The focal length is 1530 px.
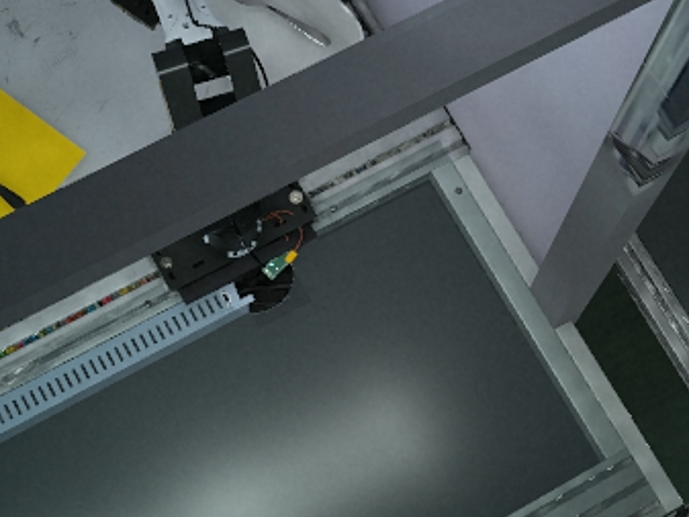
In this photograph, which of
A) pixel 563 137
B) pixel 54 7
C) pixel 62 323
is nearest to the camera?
pixel 563 137

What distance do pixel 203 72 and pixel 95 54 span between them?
496 millimetres

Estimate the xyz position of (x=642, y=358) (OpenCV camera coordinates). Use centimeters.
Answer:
(51.6, 17.3, 262.1)

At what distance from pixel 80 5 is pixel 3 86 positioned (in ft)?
0.476

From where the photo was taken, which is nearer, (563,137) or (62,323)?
(563,137)

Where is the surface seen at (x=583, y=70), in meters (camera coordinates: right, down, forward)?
(0.227, -0.179, 1.452)

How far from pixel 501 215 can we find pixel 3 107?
0.631 metres

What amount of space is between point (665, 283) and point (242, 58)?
2.242 ft

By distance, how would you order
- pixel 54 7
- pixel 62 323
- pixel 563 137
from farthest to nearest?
pixel 54 7
pixel 62 323
pixel 563 137

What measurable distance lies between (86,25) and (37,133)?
15.8 cm

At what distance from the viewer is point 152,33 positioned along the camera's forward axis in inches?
76.68

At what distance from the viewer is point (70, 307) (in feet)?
6.032

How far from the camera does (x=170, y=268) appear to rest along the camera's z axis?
183.4 cm

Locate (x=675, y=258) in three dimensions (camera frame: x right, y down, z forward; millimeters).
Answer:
(409, 0, 1878)

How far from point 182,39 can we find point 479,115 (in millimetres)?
483

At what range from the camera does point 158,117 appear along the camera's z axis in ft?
6.277

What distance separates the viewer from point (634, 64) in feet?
4.387

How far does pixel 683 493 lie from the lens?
2.551 m

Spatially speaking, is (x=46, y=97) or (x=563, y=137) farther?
(x=46, y=97)

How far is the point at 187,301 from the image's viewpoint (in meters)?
1.833

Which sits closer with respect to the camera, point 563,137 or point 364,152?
point 563,137

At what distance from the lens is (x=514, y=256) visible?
187.9 centimetres

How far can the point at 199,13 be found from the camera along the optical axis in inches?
57.87
